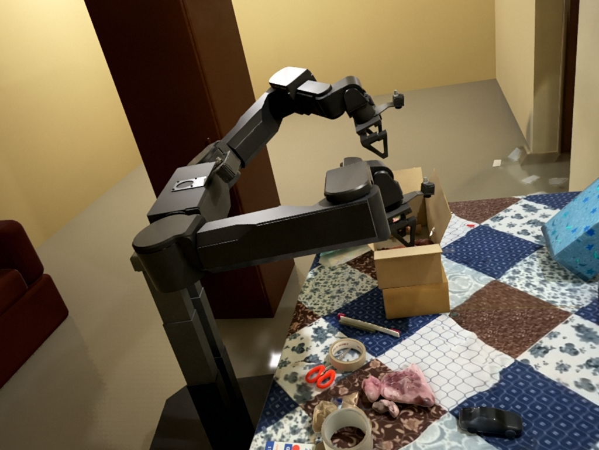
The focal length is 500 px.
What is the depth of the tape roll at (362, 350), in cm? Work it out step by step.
Physical size ≈ 8.1 cm
Opposite edges: (328, 354), (366, 354)
Size in the image = 366 − 328 = 38 px
Depth = focal length × physical size / size in the image = 500 × 8.1 / 38 = 106.6 cm
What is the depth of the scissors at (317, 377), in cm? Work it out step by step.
Physical size ≈ 6.3 cm
Opposite edges: (306, 381), (335, 372)
Size in the image = √((335 − 306)² + (381 − 372)²) = 30 px
Depth = focal length × physical size / size in the image = 500 × 6.3 / 30 = 105.0 cm
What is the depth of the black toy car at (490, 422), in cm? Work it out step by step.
Physical size ≈ 4.3 cm
Opposite edges: (489, 432), (492, 407)
Size in the image = √((492 − 489)² + (432 − 407)²) = 25 px
Depth = focal length × physical size / size in the image = 500 × 4.3 / 25 = 86.0 cm
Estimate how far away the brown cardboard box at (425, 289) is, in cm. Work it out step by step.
Physical size ≈ 14.9 cm
Opposite edges: (383, 295), (448, 287)
Size in the image = √((448 − 383)² + (295 − 287)²) = 65 px
Depth = focal length × physical size / size in the image = 500 × 14.9 / 65 = 114.6 cm
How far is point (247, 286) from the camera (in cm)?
237.0
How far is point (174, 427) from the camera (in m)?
1.66
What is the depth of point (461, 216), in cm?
155.4
